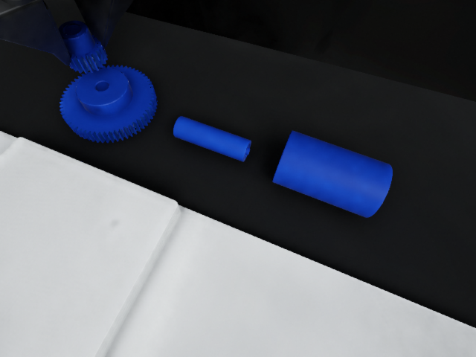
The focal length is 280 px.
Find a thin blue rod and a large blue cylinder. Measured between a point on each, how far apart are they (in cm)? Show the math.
Thin blue rod: pixel (183, 129), depth ≈ 17.6 cm
Large blue cylinder: pixel (309, 159), depth ≈ 14.8 cm
Offset in the image plane ≈ 7.6 cm
Depth offset = 17.6 − 14.8 = 2.8 cm
Total distance = √(offset in the image plane² + depth offset²) = √(7.6² + 2.8²) = 8.1 cm
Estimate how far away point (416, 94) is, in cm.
21.6
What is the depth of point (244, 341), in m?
0.131
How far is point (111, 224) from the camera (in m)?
0.140
